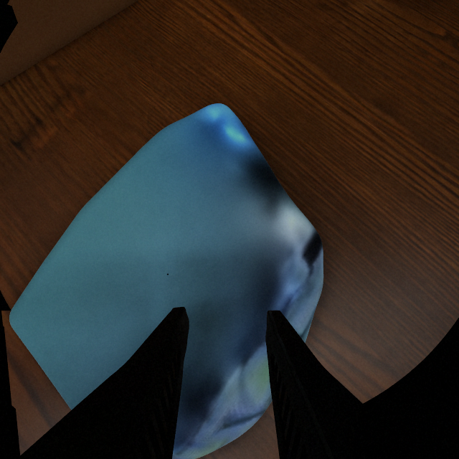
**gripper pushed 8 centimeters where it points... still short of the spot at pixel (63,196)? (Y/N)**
Y.

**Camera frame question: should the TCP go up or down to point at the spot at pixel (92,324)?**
Down.

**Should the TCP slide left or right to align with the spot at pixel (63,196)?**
Left.

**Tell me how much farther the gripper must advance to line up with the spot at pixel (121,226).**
9.0 centimeters.

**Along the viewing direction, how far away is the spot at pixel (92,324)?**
17.6 centimeters.

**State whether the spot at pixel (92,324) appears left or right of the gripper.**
Left.

